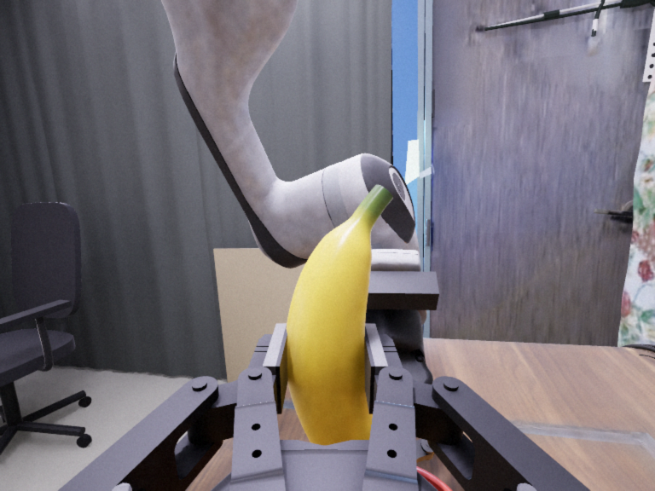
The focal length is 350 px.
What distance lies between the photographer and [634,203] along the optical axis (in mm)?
703

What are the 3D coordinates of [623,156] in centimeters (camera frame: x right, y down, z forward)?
(129.6, -39.0, 151.2)

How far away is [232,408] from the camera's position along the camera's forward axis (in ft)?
0.392

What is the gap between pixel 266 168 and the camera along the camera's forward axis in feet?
1.257

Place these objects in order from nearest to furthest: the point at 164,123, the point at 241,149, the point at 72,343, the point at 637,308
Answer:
the point at 241,149 < the point at 637,308 < the point at 72,343 < the point at 164,123

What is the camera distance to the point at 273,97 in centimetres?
170.6

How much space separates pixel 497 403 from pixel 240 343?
5.626 ft

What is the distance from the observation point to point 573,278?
5.395 ft

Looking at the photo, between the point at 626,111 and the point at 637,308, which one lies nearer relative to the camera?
the point at 637,308

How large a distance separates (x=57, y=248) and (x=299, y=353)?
1.964m

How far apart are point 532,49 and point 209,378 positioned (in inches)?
74.60

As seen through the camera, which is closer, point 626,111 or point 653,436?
point 653,436

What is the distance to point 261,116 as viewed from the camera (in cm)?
172.6

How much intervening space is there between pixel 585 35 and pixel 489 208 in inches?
31.42

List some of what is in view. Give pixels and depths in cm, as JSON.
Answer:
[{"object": "yellow banana", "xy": [326, 351], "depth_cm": 14.2}]

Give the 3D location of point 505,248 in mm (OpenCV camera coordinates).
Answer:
(863, 14, 1679)

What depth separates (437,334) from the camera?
1.825 m

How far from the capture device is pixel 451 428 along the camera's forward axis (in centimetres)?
11.7
